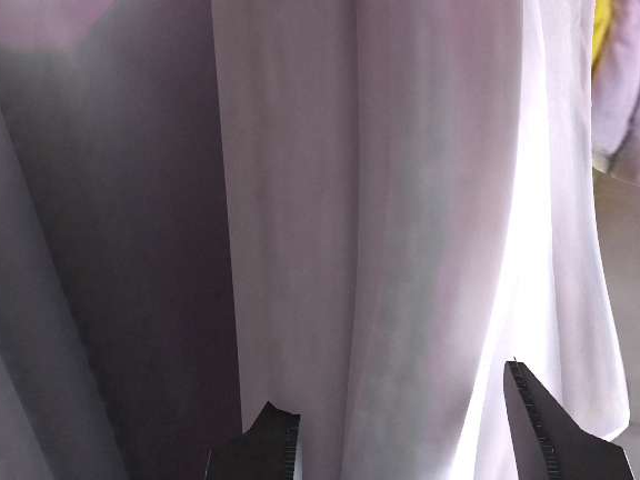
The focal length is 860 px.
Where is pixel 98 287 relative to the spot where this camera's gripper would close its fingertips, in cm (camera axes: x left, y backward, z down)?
(6.3, -0.9, -1.6)

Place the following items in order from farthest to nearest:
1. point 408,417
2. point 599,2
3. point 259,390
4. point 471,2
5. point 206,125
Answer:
point 599,2, point 206,125, point 259,390, point 408,417, point 471,2

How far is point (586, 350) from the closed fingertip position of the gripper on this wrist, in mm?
187

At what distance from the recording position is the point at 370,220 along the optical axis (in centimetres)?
13.9

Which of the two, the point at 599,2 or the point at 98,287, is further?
the point at 599,2

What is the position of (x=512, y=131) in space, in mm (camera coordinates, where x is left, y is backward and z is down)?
(-28, -126, -16)

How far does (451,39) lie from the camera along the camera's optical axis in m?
0.116

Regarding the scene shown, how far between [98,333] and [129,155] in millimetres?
40

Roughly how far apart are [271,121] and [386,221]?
2.4 cm

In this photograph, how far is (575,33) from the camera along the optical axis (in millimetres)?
367

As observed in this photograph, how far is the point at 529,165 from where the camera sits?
23.3cm

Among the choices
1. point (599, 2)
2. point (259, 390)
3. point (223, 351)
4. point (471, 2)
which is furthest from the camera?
point (599, 2)

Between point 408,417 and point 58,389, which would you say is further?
point 58,389

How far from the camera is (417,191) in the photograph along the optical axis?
12.4 centimetres

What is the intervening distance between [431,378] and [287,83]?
5.1 centimetres

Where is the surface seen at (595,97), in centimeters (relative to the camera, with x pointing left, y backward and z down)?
(-32.4, -100.3, -16.9)

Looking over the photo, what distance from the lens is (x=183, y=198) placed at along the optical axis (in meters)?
0.198

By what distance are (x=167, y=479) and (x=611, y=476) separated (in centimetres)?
12.0

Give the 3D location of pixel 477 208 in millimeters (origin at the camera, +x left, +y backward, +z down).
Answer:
(-23, -125, -5)

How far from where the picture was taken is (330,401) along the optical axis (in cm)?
14.7

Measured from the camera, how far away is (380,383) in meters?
0.136

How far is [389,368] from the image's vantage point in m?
0.134

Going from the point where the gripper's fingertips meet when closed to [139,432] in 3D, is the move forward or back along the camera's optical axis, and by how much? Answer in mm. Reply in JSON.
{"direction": "forward", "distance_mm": 32}

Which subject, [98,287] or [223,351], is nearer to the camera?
[98,287]

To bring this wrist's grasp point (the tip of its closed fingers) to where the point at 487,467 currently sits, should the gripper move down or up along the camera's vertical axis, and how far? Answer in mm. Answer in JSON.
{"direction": "down", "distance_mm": 36}

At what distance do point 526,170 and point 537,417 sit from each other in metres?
0.099

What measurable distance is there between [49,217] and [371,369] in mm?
75
